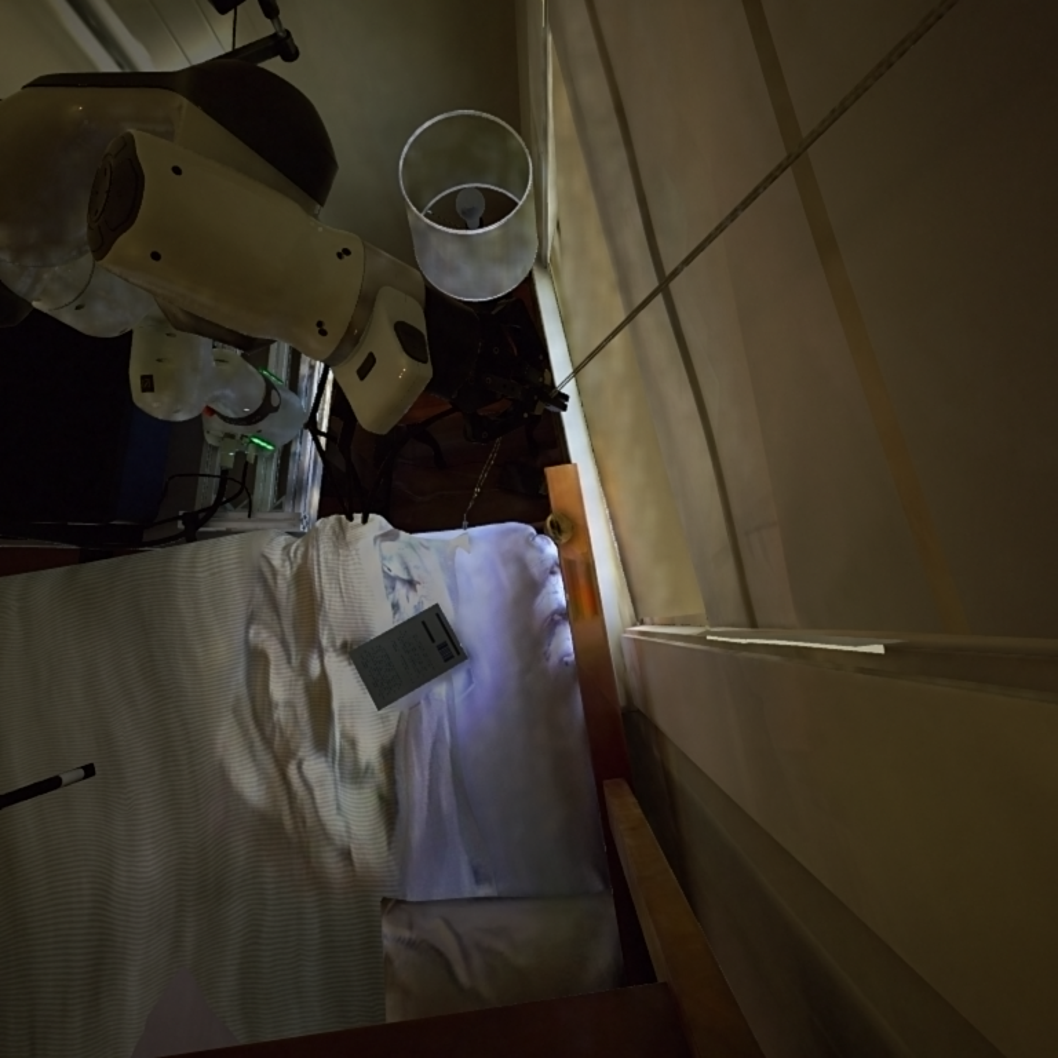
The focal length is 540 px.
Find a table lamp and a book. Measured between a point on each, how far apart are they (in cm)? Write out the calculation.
Table lamp: at (488, 265), depth ≈ 112.0 cm
Book: at (418, 635), depth ≈ 107.3 cm
Difference in the image plane ≈ 76.8 cm
Depth difference = 112.0 − 107.3 = 4.7 cm
Distance = √(difference in the image plane² + depth difference²) = √(76.8² + 4.7²) = 76.9 cm
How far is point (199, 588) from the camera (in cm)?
107.7
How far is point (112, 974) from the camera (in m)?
1.004
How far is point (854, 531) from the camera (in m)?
0.258
